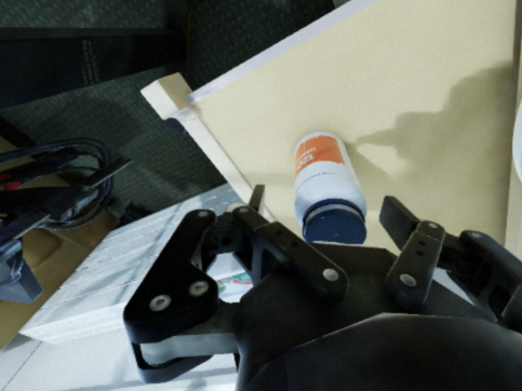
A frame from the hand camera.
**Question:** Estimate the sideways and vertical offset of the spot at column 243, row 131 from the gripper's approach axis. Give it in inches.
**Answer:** 2.7 in to the left, 1.6 in up.

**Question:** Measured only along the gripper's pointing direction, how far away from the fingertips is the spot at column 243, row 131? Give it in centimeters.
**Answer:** 5.4 cm.

